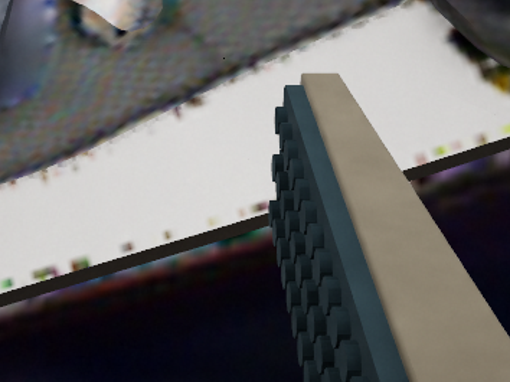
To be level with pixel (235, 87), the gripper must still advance 7.1 inches.
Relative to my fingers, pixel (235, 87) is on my right.
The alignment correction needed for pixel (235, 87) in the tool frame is 1.5 inches right and 2.9 inches down.
